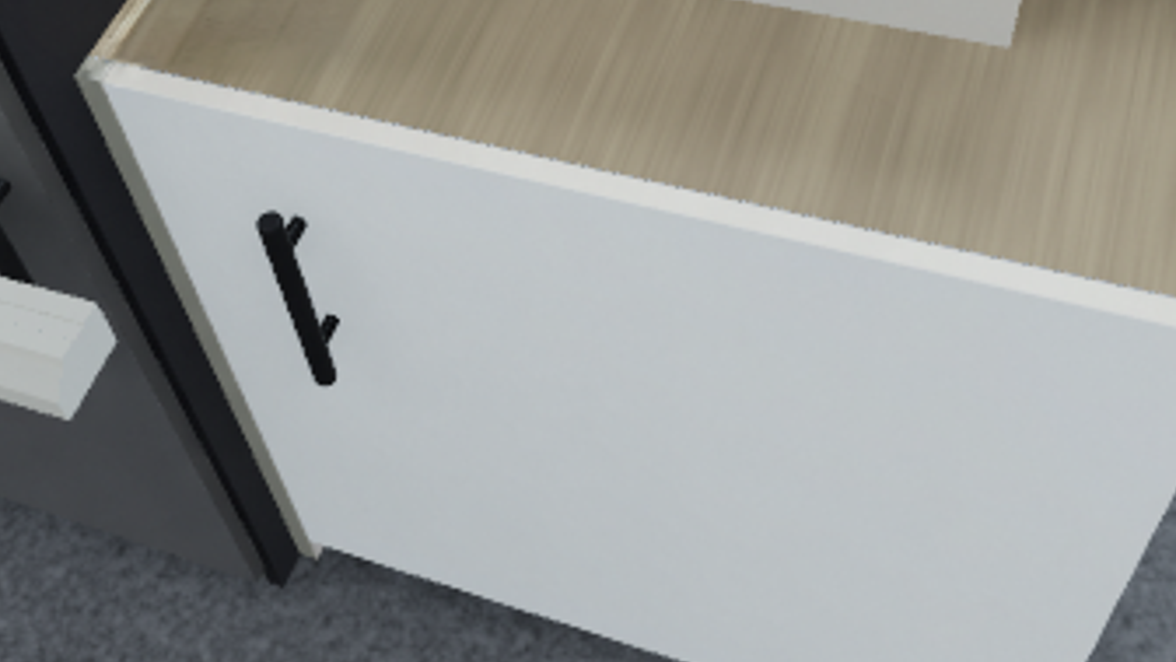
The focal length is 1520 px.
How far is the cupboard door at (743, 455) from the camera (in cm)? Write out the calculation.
Actual span ≈ 45.8 cm
Edge pixels: (217, 338), (1147, 545)
Span in pixels = sqrt((1147 - 217)^2 + (545 - 338)^2) = 953 px
Distance from the camera = focal length * actual span / span in pixels = 1520 * 45.8 / 953 = 73.0 cm
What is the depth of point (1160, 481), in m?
0.595
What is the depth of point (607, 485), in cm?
77.9
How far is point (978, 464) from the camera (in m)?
0.634
